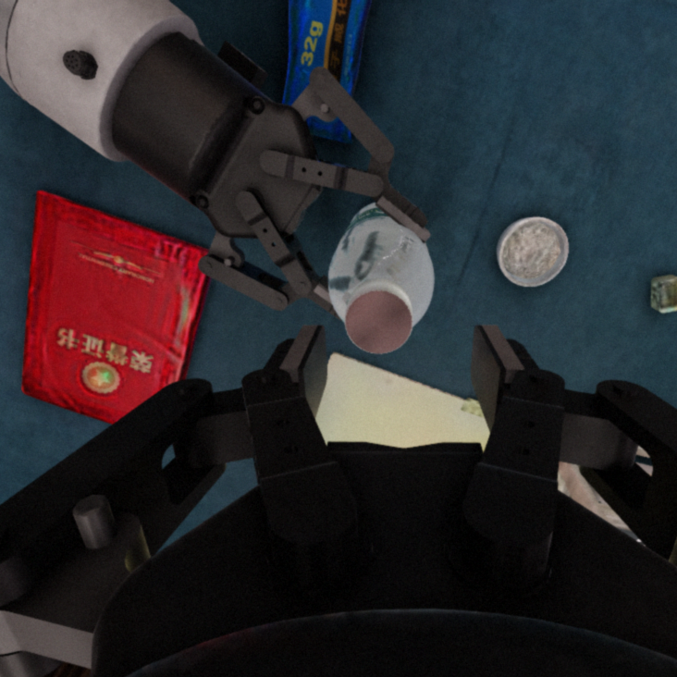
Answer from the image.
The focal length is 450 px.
Question: What vertical correction in the tool frame aligns the tool tip with the surface at <666, 375>, in millimeters?
Answer: 143mm down

Question: To aim at the surface at <275, 87>, where should the TCP go, across and up or down, in millimeters?
Answer: 96mm left and 110mm up

Question: How far do the arm's fingertips sit from the red certificate folder seen at <82, 267>, in millimeters?
Answer: 384mm

